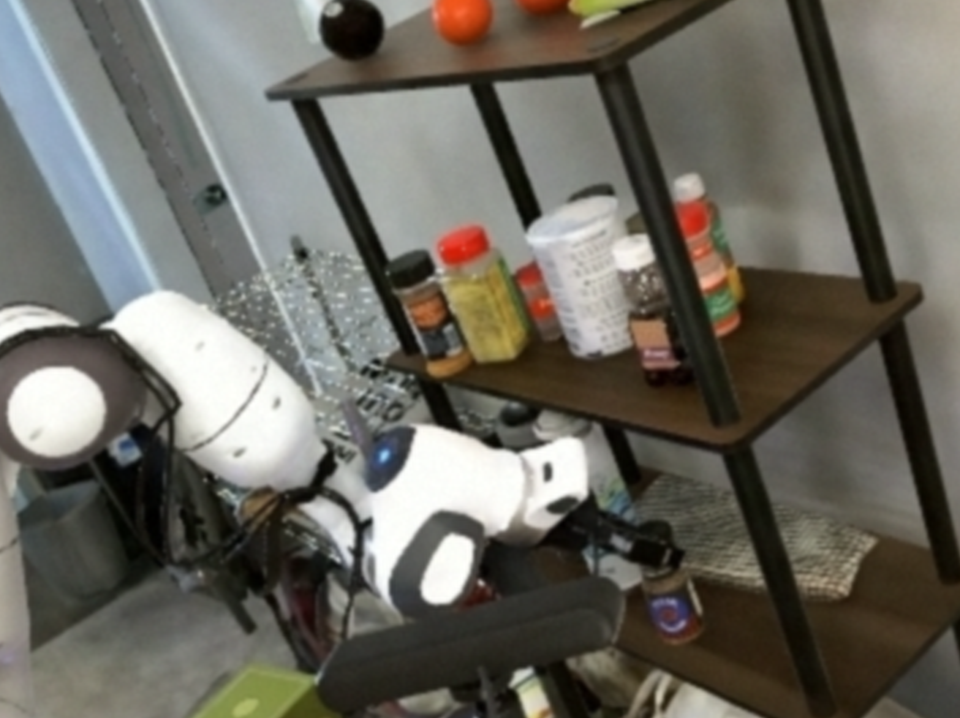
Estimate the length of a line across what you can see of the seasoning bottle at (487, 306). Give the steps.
Actual size ≈ 12.3 cm
Endpoints: (469, 261), (509, 361)
Apparent size = √((509 - 469)² + (361 - 261)²) = 108 px
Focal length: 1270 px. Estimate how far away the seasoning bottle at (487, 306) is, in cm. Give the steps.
Distance from the camera = focal length · actual size / apparent size = 1270 · 12.3 / 108 = 144.6 cm
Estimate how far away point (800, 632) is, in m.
1.22
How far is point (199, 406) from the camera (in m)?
1.03
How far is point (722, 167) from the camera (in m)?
1.52
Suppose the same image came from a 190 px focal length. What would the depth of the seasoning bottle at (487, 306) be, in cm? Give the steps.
Distance from the camera = focal length · actual size / apparent size = 190 · 12.3 / 108 = 21.6 cm
